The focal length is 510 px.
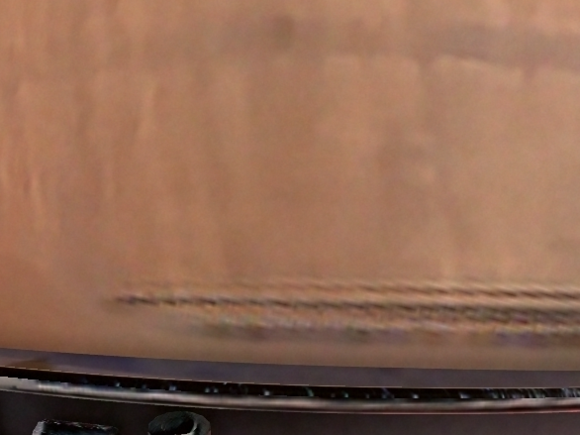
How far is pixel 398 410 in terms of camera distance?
0.093 meters

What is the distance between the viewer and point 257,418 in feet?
0.404

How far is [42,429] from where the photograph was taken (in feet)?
0.378

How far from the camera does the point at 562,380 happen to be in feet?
0.376

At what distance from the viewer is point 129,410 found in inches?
4.90

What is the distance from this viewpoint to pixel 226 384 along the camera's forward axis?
0.095m

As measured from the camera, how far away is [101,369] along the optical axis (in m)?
0.115

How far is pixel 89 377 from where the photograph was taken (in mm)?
96

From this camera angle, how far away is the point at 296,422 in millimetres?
123
